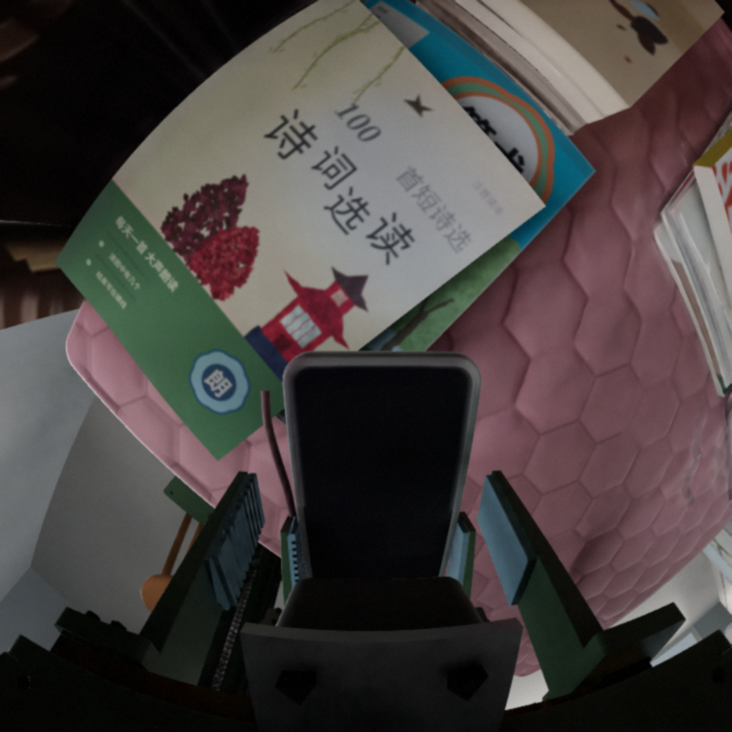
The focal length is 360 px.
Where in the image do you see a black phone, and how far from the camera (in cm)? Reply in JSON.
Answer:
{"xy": [378, 467], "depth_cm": 15.8}

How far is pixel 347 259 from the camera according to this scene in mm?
194

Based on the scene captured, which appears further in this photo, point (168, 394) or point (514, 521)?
point (168, 394)

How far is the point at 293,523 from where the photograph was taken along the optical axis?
16.7 centimetres

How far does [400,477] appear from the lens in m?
0.161

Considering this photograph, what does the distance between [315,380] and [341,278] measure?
0.076 metres

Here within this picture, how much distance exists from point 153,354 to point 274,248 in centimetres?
10.6

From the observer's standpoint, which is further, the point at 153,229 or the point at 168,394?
the point at 168,394

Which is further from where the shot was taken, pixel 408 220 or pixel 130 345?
pixel 130 345

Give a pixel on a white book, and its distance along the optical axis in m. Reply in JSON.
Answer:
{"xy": [698, 226], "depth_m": 0.197}

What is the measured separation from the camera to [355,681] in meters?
0.026

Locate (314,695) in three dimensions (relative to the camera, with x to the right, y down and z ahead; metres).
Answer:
(-0.005, 0.033, 0.025)

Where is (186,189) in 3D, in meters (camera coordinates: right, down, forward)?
(-0.106, -0.104, 0.178)

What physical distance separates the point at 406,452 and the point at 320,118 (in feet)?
0.596

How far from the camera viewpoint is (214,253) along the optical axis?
0.192m

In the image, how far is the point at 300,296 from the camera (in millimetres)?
200

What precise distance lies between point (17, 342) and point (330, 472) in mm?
683

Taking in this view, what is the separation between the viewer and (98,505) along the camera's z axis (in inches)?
45.48

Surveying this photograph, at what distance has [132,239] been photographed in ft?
0.606
